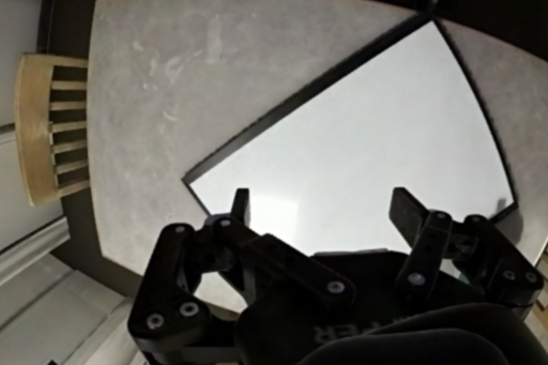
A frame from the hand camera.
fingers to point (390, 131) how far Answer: The gap is 32.7 cm.
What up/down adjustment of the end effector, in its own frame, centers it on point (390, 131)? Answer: Move the gripper 2.1 cm down.
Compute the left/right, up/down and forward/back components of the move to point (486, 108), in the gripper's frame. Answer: Move the gripper 36.5 cm right, 3.6 cm up and 24.7 cm forward.
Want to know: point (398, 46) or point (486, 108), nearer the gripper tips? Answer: It's point (398, 46) that's closer.
